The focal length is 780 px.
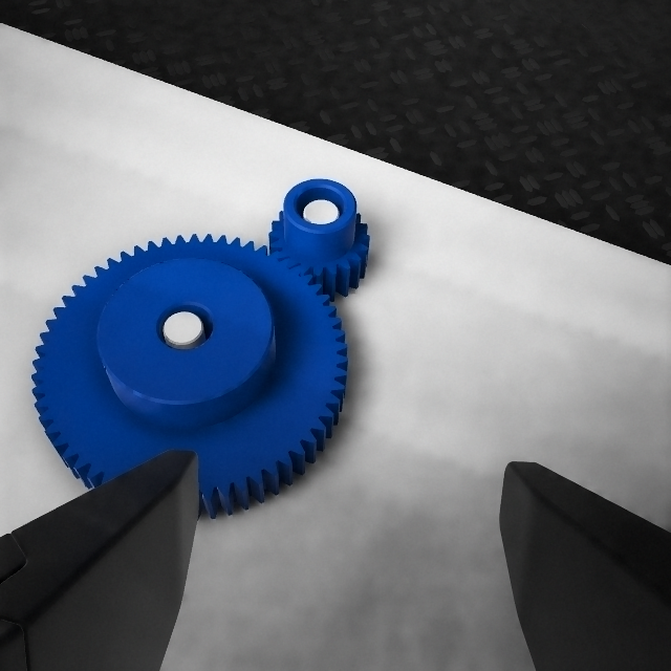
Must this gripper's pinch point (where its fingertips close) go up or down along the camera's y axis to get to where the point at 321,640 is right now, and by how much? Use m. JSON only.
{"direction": "down", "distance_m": 0.031}

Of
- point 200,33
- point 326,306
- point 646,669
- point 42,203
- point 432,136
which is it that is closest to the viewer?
point 646,669

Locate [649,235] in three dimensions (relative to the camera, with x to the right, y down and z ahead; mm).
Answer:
(80, -26, 199)

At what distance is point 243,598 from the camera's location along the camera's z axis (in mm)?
140

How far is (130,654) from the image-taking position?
0.268ft

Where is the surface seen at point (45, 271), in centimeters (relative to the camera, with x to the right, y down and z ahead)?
(-6.6, -1.5, 17.7)

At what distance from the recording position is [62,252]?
18.1 centimetres

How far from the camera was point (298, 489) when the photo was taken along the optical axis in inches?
5.95

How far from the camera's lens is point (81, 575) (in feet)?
0.222

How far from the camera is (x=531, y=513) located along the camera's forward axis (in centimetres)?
9.6

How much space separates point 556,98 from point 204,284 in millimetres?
131

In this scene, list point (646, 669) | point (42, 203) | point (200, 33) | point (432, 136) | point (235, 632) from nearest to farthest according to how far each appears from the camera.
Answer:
point (646, 669)
point (235, 632)
point (42, 203)
point (432, 136)
point (200, 33)

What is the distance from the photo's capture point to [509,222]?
19.0 centimetres

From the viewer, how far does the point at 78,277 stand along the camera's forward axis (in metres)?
0.177

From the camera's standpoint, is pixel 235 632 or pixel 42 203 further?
pixel 42 203

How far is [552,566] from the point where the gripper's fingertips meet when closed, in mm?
32

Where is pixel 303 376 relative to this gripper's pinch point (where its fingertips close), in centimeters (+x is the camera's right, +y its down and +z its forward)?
(-0.9, -1.4, 4.2)

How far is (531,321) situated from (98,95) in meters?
0.129

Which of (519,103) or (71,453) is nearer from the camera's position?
(71,453)

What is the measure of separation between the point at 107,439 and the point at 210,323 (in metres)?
0.029

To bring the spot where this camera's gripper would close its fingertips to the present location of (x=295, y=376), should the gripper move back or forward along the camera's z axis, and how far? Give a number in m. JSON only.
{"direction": "forward", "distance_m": 0.042}

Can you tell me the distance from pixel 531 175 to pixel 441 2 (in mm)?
77

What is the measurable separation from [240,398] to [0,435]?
2.00 inches

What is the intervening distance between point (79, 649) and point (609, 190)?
181 millimetres

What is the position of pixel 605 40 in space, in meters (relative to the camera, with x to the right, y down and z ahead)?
(0.084, -0.092, 0.241)

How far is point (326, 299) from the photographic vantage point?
0.164 m
